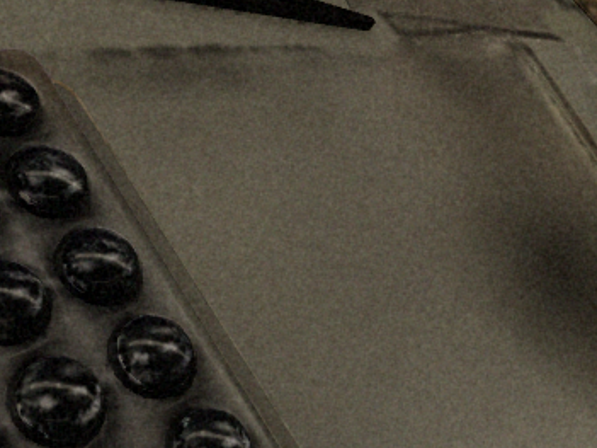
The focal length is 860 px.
depth reading for the black tweezers at pixel 291,7: 34.4 cm
distance camera to pixel 186,341: 15.9 cm
pixel 63,159 depth (from camera): 16.7 cm
pixel 43,375 camera depth: 14.1 cm
Euclidean distance pixel 50,355 to the black tweezers at pixel 291,7: 22.7 cm
pixel 50,355 camera range: 14.9 cm
pixel 84,389 observed depth: 14.3 cm
pixel 232,421 camera distance: 15.4 cm
